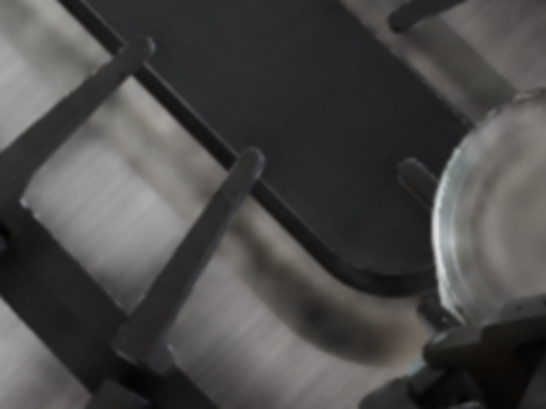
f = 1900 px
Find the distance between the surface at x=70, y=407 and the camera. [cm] 67 centimetres.
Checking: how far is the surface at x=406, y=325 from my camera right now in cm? 66 centimetres.
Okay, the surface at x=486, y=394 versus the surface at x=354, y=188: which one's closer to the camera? The surface at x=486, y=394.
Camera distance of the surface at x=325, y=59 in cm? 66 centimetres.
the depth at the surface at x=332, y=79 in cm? 66 centimetres.
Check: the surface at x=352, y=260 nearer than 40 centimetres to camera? No.
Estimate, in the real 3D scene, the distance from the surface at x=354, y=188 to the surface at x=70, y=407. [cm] 13 centimetres.
